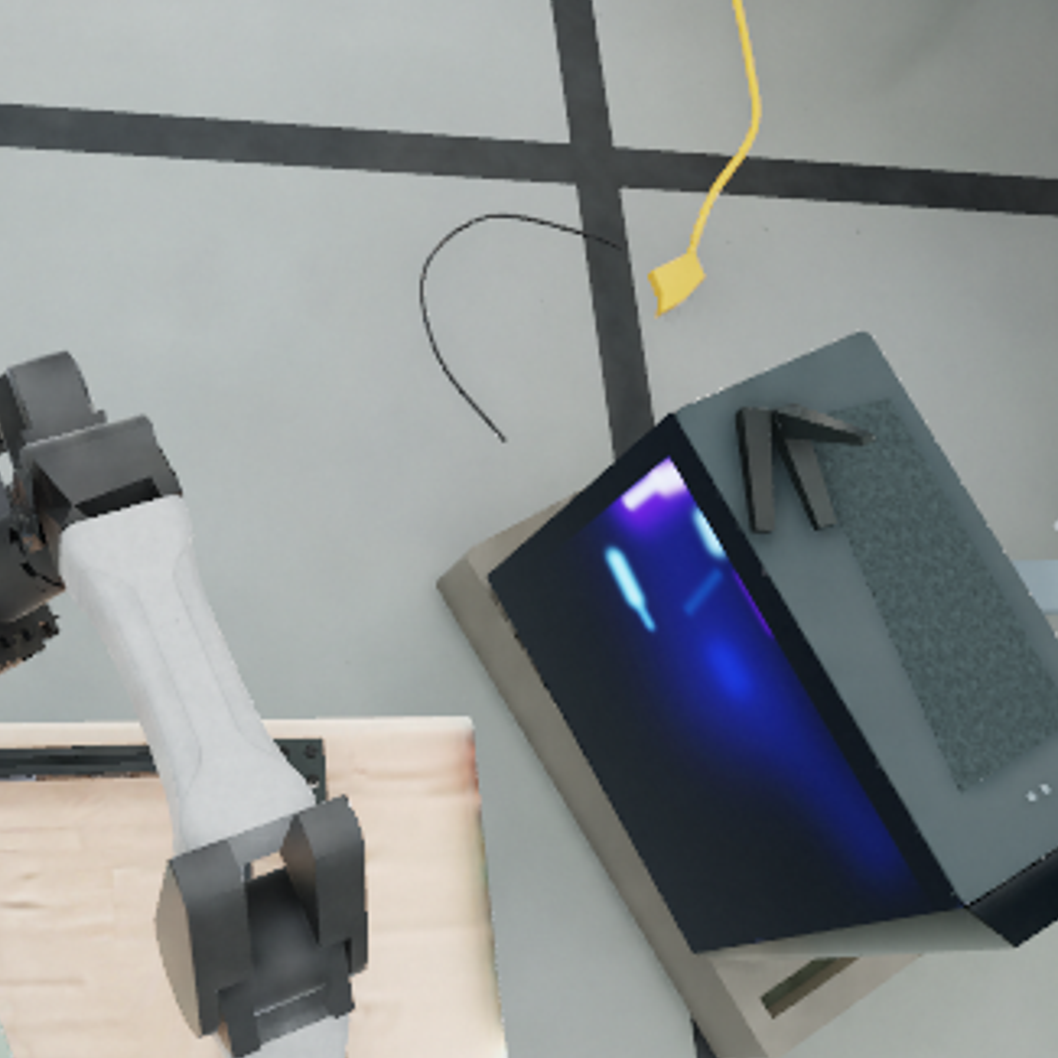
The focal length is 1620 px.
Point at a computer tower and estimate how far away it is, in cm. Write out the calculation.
Position in the image: (721, 724)
Edges: (650, 430), (970, 949)
Span in pixels = √((970 − 650)² + (949 − 430)²) = 610 px
Real span ≈ 56.0 cm
Distance = focal length × real span / span in pixels = 1620 × 56.0 / 610 = 148.7 cm
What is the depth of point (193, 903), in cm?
72.2
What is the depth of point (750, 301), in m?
2.403
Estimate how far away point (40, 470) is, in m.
0.829
